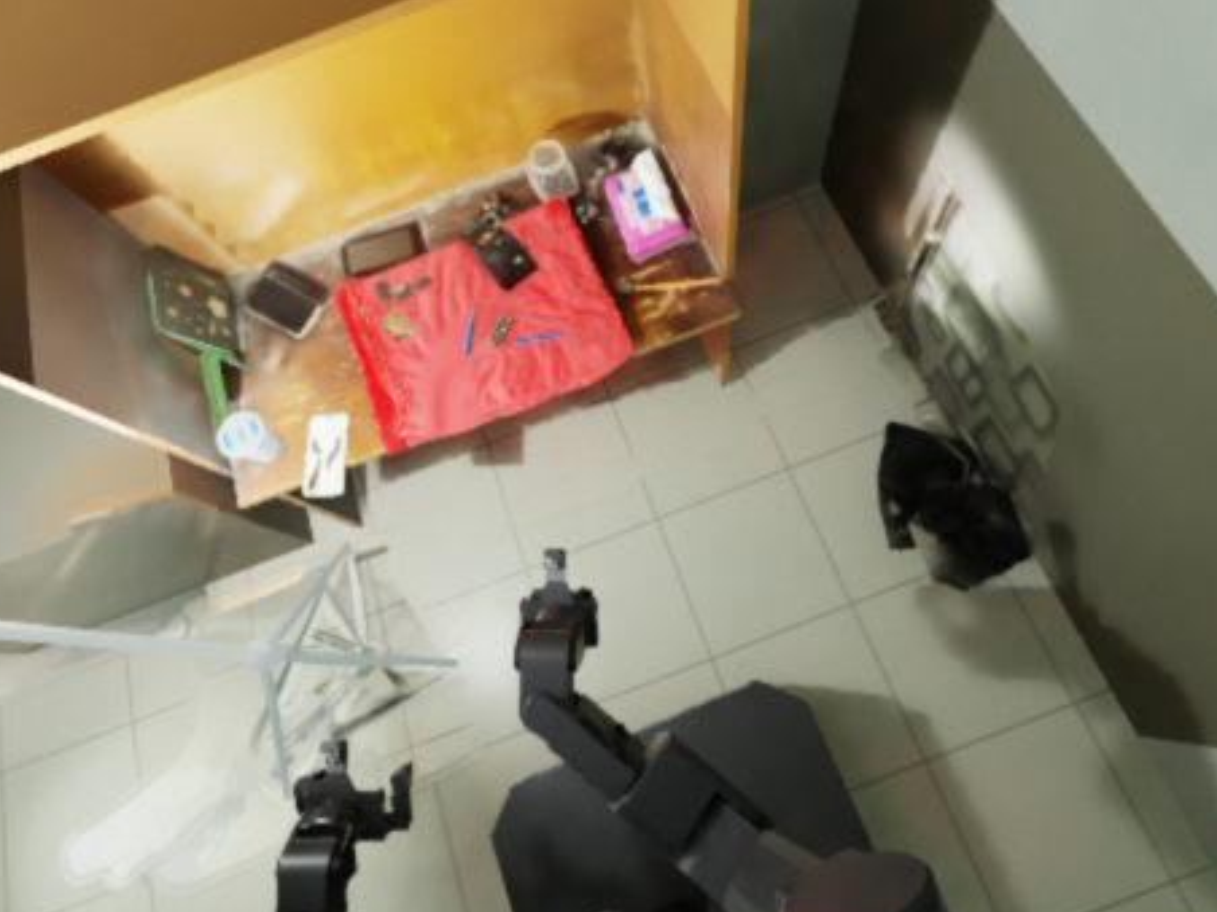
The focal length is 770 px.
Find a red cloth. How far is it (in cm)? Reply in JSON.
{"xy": [402, 396], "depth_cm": 131.5}
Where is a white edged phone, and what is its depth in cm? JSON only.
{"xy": [275, 297], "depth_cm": 142.8}
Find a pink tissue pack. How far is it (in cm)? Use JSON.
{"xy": [652, 221], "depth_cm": 136.4}
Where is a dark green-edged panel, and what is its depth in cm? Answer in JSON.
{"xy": [203, 299], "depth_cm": 139.8}
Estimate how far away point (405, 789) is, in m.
0.983
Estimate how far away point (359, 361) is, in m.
1.365
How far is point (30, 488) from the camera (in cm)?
140.2
